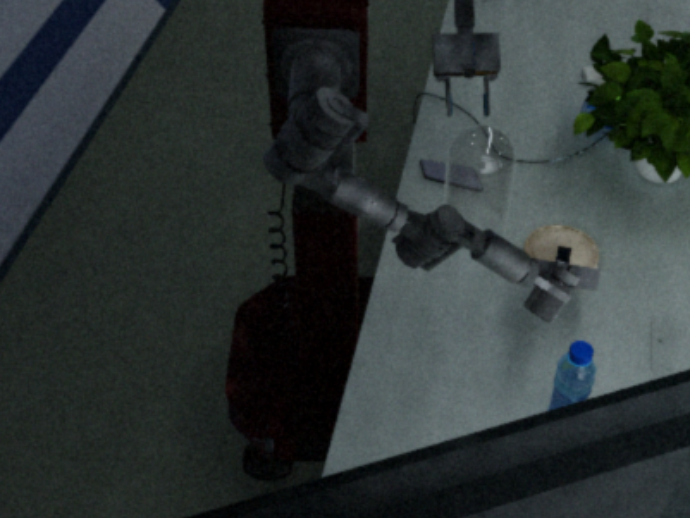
Is the surface at (492, 455) farther from the camera than the surface at (432, 140)? True or false? False
how far behind the surface at (441, 455), depth-wise, is the surface at (591, 276)? Reply in plain English. Along the optical axis, the surface at (591, 276) is offset behind the surface at (441, 455) by 3.4 feet.
I want to know how far the surface at (360, 363) is from the camera. Reply in plain English. From where the picture was taken, the surface at (360, 363) is about 6.3 feet away.
From this vantage point, how far off is the surface at (250, 401)? Reply in plain English. The distance between the lens and the surface at (250, 401) is 7.9 feet.
Report the point-to-point distance between the surface at (351, 157) and the surface at (432, 140). Reply in plain English. The direct distance between the surface at (351, 157) and the surface at (432, 140) works out to 1.6 feet.
How far off is the surface at (351, 157) from whoever took this picture? Reply in plain English. By my estimate, the surface at (351, 157) is 6.5 feet from the camera.
